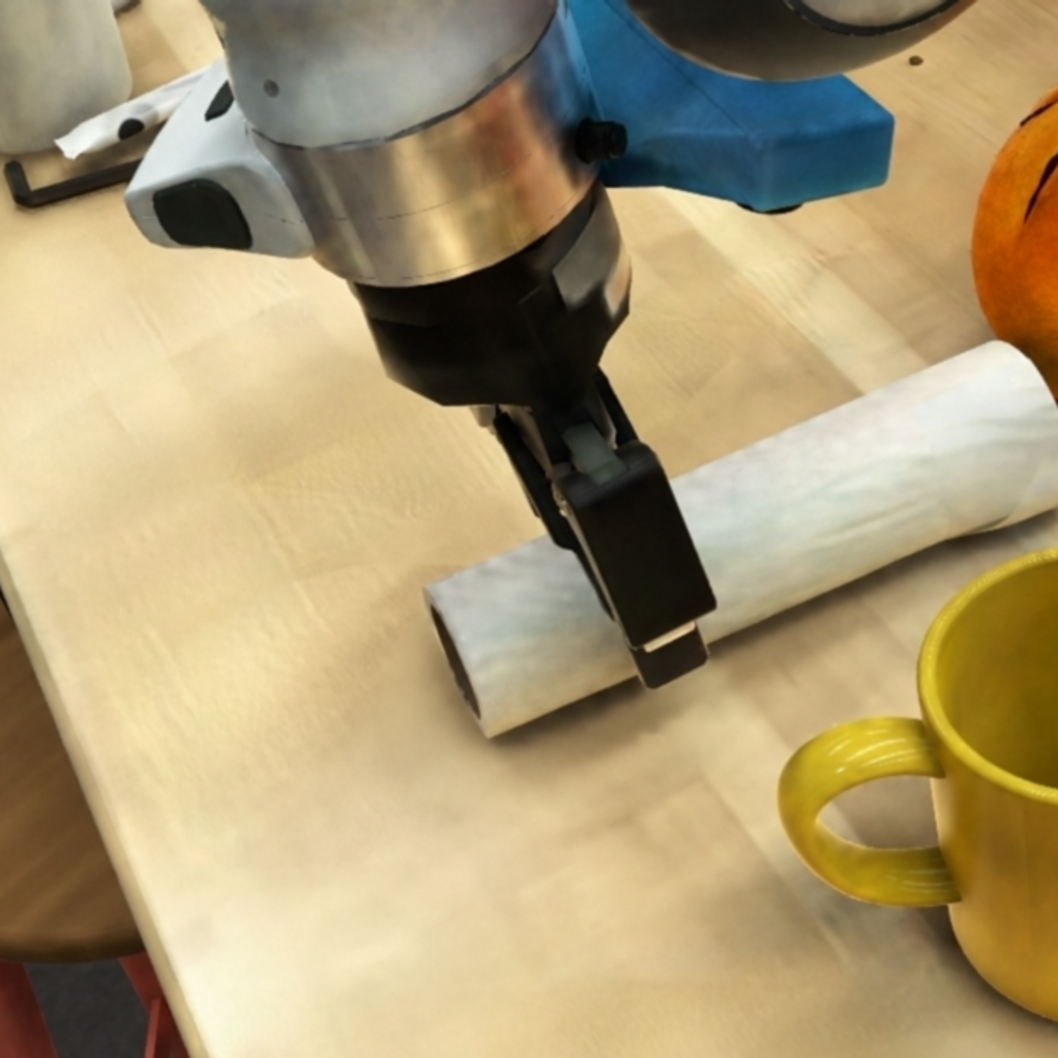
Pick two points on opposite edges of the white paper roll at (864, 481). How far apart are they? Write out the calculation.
True size ≈ 5.2 cm
Edges: (836, 407), (895, 560)
Size in pixels = √((895 - 836)² + (560 - 407)²) = 164 px
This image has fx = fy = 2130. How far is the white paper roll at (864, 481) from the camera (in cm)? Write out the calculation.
Depth = focal length × true size / size in pixels = 2130 × 5.2 / 164 = 67.5 cm
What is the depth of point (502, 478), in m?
0.777
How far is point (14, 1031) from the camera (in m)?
1.213
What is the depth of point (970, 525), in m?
0.678
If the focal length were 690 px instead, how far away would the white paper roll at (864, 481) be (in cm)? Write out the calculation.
Depth = focal length × true size / size in pixels = 690 × 5.2 / 164 = 21.9 cm
